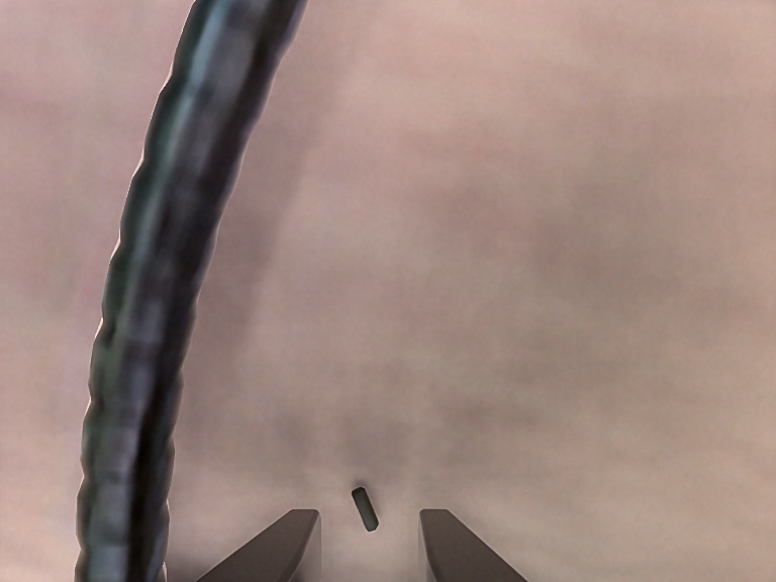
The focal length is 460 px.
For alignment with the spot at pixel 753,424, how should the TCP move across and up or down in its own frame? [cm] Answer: right 6.2 centimeters, up 1.4 centimeters
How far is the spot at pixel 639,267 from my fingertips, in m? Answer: 0.058 meters
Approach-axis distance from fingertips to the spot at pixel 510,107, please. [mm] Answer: 9 millimeters
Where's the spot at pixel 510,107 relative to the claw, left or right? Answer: right
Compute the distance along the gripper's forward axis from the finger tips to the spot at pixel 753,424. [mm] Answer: 10 millimeters
